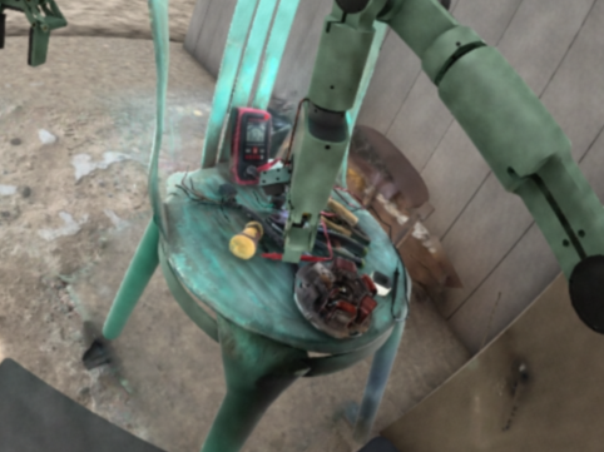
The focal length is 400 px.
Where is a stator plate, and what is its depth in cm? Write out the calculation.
Pixel: (338, 283)
Edges: (305, 264), (368, 327)
Size in pixels = sqrt((368 - 305)**2 + (327 - 264)**2) = 89 px
Physical size ~ 11.9 cm
Distance from the camera = focal length * physical size / size in pixels = 400 * 11.9 / 89 = 53.5 cm
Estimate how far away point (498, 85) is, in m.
0.229
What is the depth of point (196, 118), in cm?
175.0
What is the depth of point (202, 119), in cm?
176.2
